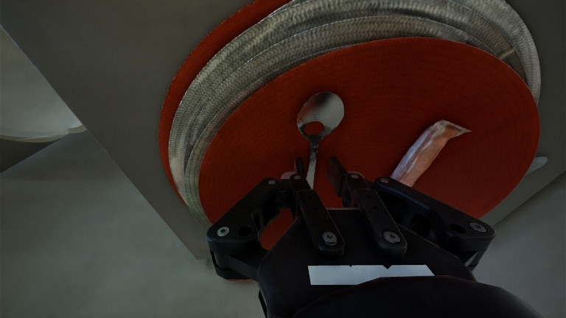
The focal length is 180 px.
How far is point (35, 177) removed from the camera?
2.042 ft

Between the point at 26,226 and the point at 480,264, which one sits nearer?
the point at 480,264

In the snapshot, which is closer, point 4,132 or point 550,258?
point 550,258

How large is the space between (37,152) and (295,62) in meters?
1.194

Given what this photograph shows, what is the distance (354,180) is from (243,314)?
37.8 cm

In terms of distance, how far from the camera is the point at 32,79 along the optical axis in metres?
0.568

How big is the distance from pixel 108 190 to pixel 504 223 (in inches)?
38.95

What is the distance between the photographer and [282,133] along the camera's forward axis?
0.162 m

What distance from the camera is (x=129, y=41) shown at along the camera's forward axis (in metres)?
0.130

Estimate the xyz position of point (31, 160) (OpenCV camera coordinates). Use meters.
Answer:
(-0.988, 0.004, 0.698)

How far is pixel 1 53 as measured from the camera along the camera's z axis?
0.546 metres

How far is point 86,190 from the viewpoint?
0.578m

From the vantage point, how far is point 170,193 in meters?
0.237

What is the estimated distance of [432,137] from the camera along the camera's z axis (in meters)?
0.160

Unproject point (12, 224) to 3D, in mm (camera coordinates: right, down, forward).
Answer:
(-736, 179, 483)

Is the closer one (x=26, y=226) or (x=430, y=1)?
(x=430, y=1)

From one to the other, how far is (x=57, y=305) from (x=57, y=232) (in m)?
0.211
